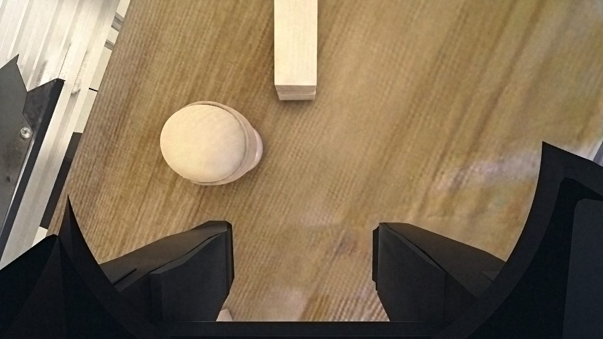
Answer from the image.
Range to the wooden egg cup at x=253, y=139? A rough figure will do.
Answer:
12 cm
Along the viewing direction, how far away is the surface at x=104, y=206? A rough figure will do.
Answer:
18 cm
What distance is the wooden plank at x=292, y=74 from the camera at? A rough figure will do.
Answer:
14 cm
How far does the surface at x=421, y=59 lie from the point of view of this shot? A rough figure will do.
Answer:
17 cm
